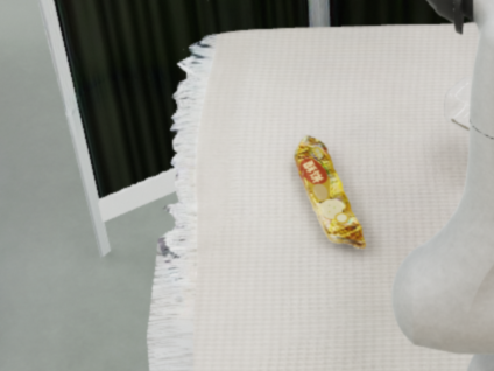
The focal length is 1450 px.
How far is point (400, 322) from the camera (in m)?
1.40
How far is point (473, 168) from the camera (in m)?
1.33
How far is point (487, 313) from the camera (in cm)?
136.2
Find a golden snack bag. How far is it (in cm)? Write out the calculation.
Pixel: (346, 228)
Opposite edges: (311, 202), (342, 188)
Apparent size = sqrt((342 - 311)^2 + (202 - 188)^2) = 34 px
True size ≈ 4.6 cm
Distance = focal length * true size / apparent size = 1450 * 4.6 / 34 = 196.2 cm
